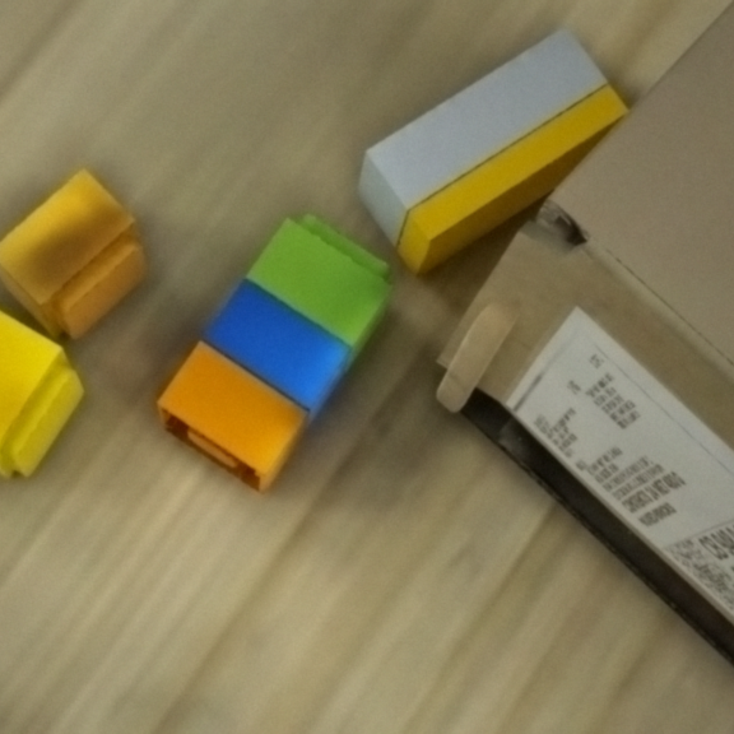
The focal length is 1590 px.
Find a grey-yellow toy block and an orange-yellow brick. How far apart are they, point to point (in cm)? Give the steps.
Grey-yellow toy block: at (464, 185), depth ≈ 40.3 cm
Orange-yellow brick: at (73, 269), depth ≈ 39.0 cm
Offset across the image ≈ 9.9 cm
Depth offset = 40.3 - 39.0 = 1.3 cm
Total distance = √(offset across the image² + depth offset²) = √(9.9² + 1.3²) = 10.0 cm
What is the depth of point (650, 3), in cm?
45.5
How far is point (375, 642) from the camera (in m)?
0.407
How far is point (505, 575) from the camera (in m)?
0.414
